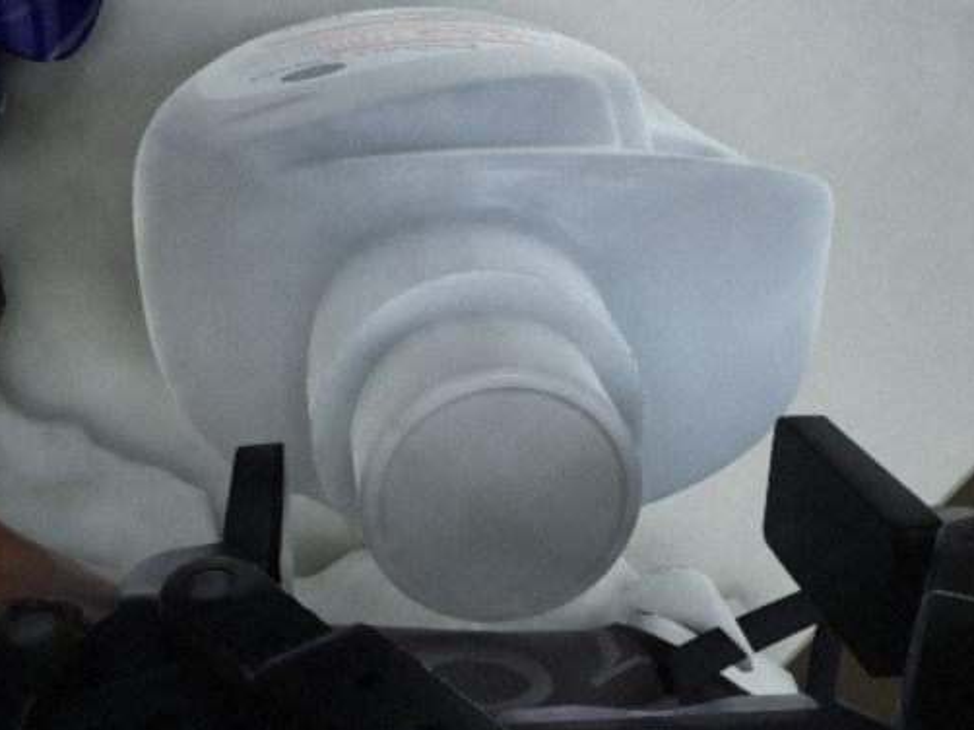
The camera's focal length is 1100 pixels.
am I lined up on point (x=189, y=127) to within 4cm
No
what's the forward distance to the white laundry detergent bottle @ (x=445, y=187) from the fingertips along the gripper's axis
4.2cm
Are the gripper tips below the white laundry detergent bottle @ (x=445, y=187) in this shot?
Yes
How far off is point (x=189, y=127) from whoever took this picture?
26.0cm
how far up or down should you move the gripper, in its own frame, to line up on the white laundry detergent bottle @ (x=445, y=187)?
3.6cm up
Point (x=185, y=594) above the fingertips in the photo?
No
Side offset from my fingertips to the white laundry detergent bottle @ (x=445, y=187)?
0.8cm left
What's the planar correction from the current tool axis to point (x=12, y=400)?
16.1cm left and 9.7cm down
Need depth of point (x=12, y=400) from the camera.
46.3cm
